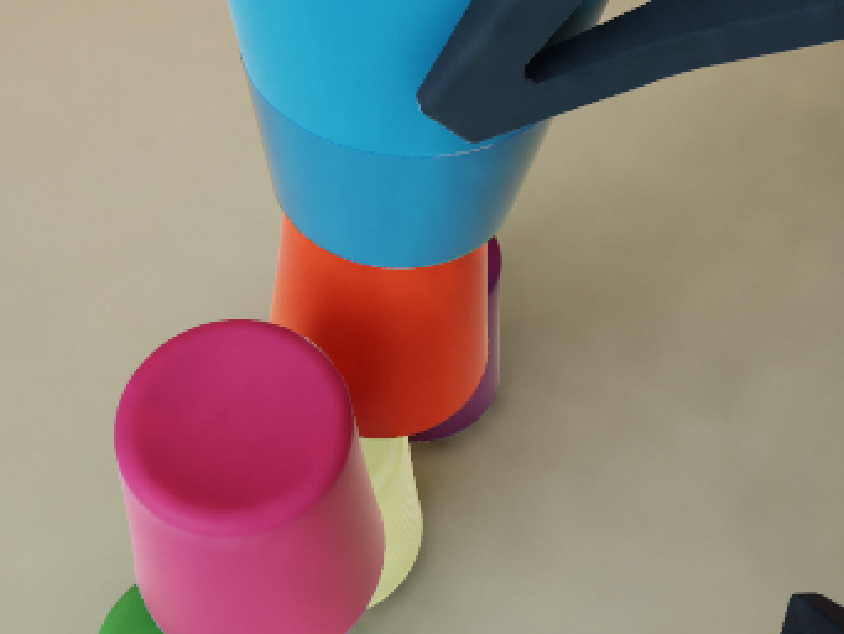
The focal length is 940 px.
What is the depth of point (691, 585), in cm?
36.5
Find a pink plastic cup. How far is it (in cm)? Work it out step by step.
Position in the image: (194, 449)
Edges: (128, 518), (368, 470)
Apparent span = √((368 - 128)² + (518 - 470)²) = 245 px
Actual span ≈ 5.9 cm
Distance from the camera = focal length × actual span / apparent span = 940 × 5.9 / 245 = 22.6 cm
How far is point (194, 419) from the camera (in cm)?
21.6
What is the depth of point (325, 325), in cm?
27.0
